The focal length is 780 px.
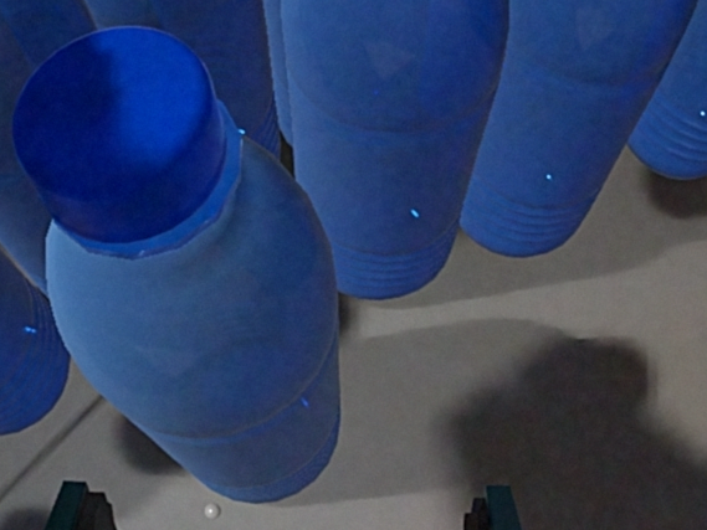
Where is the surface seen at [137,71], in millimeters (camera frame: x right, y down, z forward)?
(-29, -26, 100)

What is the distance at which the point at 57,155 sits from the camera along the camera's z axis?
0.311 feet

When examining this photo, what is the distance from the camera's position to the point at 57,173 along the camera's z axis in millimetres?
94

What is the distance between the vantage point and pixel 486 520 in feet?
0.373

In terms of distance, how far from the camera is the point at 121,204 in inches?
3.81

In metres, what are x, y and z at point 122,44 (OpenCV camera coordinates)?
(-0.032, -0.031, 0.102)

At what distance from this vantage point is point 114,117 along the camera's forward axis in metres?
0.097

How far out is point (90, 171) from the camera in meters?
0.094

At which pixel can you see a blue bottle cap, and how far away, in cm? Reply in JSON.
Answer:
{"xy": [117, 117], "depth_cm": 9.7}

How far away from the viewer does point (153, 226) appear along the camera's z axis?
0.104 metres

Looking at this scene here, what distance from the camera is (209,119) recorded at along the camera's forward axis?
10.0 cm
